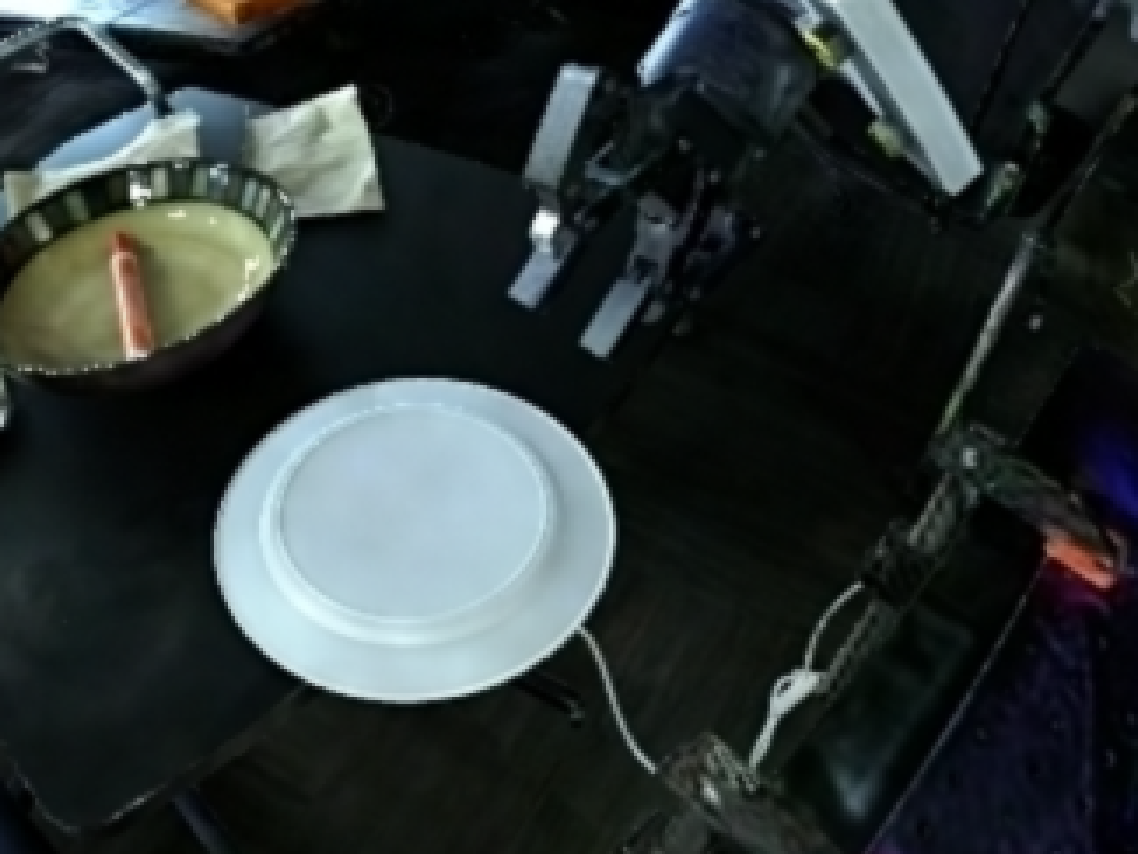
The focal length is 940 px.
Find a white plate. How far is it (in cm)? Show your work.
Pixel: (477, 558)
Endpoints: (214, 539), (615, 539)
Size in the image = 615 - 214 = 401 px
Physical size: about 18.9 cm
Depth = focal length * physical size / size in the image = 940 * 18.9 / 401 = 44.3 cm
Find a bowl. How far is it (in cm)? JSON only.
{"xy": [183, 243], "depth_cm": 54.3}
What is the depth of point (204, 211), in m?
0.54
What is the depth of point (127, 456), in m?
0.46
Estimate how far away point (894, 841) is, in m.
0.30
